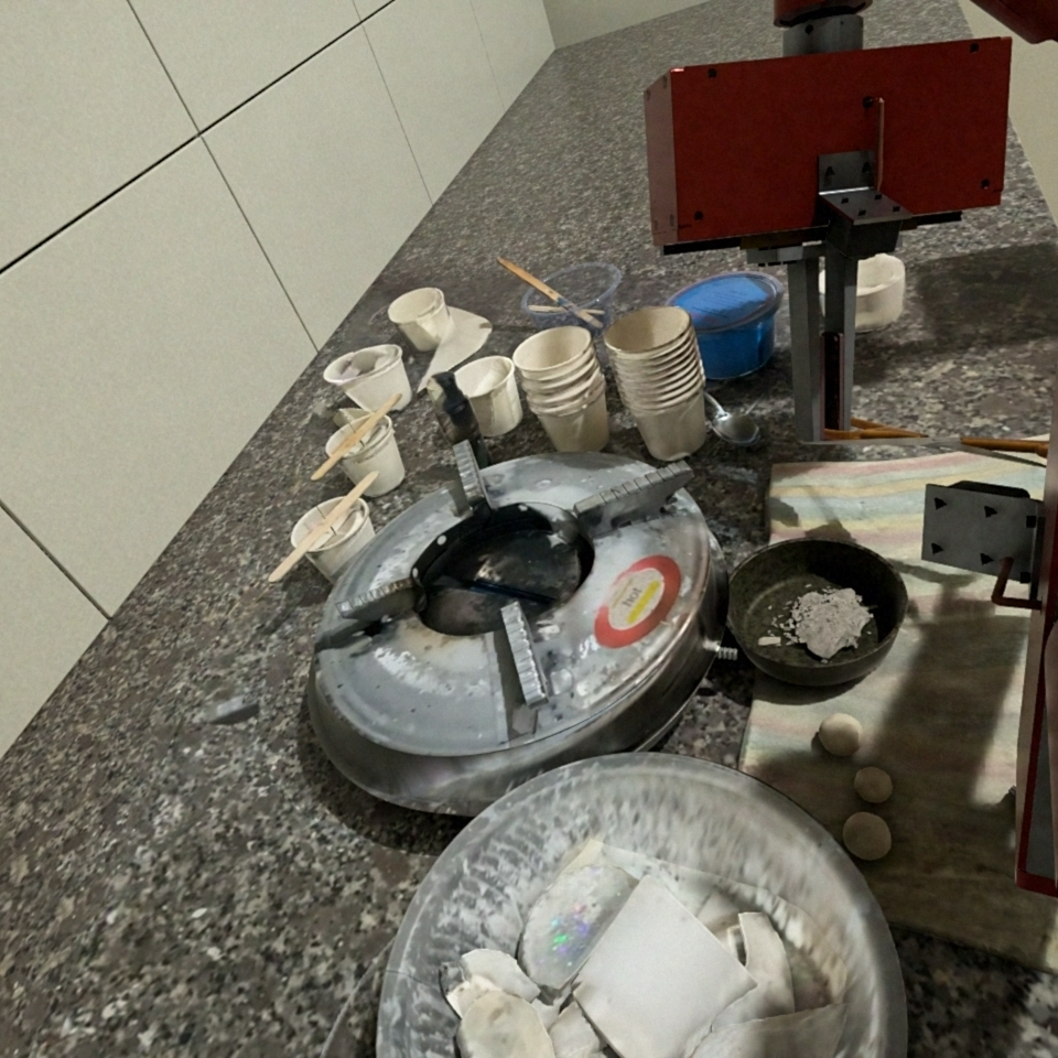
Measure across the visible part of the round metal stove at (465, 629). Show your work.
Physical size ≈ 22.2 cm
Edge pixels: (307, 690), (713, 535)
Size in pixels = √((713 − 307)² + (690 − 535)²) = 435 px
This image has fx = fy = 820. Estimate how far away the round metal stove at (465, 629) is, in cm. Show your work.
Depth = focal length × physical size ÷ size in pixels = 820 × 22.2 ÷ 435 = 41.8 cm
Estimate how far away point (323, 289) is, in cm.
92.3
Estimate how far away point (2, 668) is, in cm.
56.4
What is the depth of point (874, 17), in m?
1.154
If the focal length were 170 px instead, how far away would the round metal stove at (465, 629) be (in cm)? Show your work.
Depth = focal length × physical size ÷ size in pixels = 170 × 22.2 ÷ 435 = 8.7 cm
